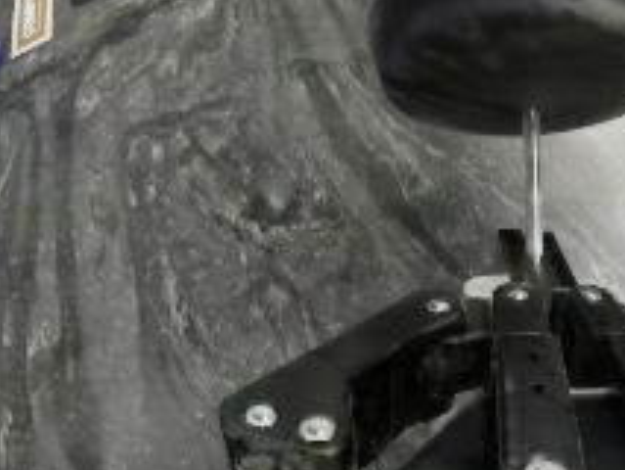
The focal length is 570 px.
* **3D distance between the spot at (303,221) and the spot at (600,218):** 5.4 in
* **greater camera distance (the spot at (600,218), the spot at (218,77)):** the spot at (218,77)
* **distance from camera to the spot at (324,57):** 11.3 in
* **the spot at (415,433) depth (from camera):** 8.8 in
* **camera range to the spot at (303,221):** 10.3 in
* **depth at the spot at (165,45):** 12.2 in
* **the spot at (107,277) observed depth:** 10.7 in
